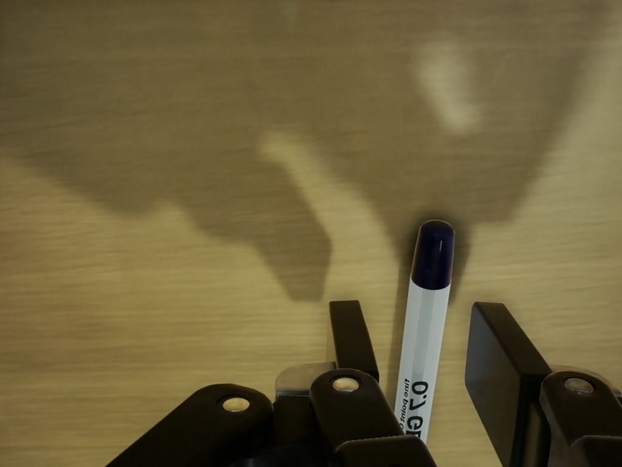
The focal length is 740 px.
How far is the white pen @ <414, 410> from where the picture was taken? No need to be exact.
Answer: It's roughly 19cm from the lens.
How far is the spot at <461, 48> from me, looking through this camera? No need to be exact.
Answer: Around 15cm.
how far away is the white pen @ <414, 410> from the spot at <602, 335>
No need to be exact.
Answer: Approximately 5cm.
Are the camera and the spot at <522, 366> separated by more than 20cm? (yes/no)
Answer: no
